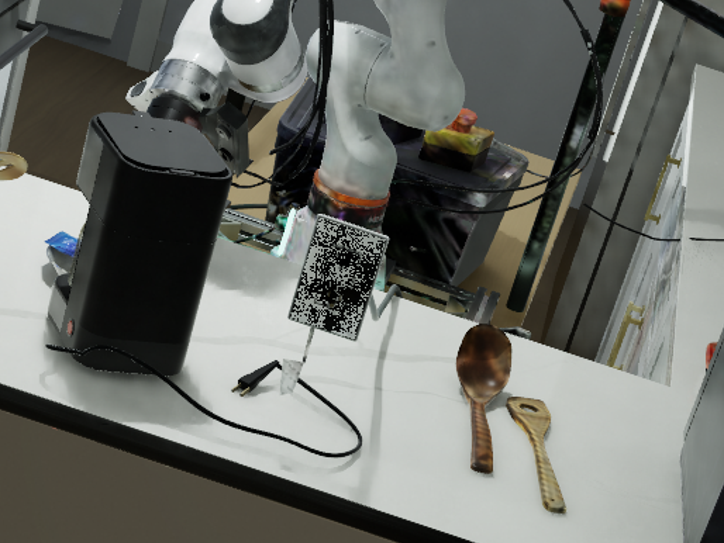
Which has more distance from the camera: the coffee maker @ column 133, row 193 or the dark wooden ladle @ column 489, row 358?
The dark wooden ladle
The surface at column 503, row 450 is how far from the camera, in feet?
8.0 feet
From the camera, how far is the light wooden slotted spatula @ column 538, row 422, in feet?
8.3 feet
